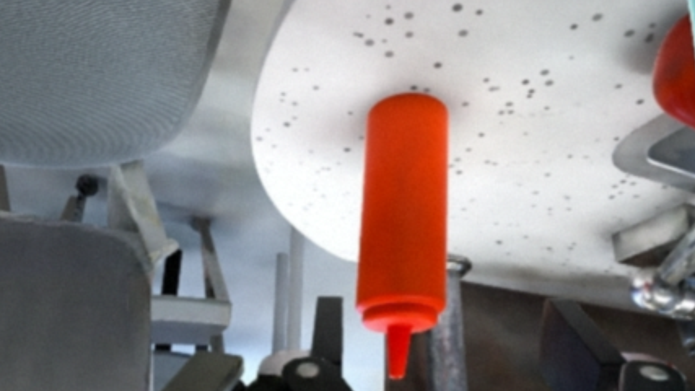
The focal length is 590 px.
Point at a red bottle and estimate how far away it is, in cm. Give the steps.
Position in the image: (412, 204)
Edge pixels: (398, 377), (407, 93)
Size in pixels = √((407 − 398)² + (377 − 93)²) = 284 px
Real size ≈ 11.1 cm
Depth = focal length × real size ÷ size in pixels = 590 × 11.1 ÷ 284 = 23.1 cm
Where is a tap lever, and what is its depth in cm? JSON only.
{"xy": [648, 285], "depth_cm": 32.3}
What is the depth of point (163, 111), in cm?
39.8
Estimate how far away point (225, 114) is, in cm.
120.3
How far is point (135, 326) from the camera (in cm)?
42.5
